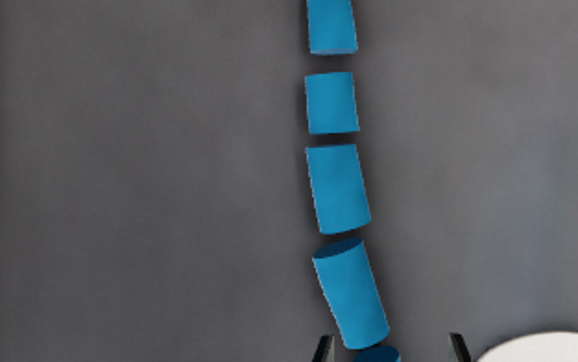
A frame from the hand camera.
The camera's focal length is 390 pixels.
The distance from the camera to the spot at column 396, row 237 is 240 mm.
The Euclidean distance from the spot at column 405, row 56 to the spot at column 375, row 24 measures 26 mm.
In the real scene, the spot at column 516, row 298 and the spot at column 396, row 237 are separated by 89 mm, point to point.
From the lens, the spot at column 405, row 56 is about 219 mm away.
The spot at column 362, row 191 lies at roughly 223 mm from the camera.
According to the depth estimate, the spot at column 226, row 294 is 267 mm from the camera.
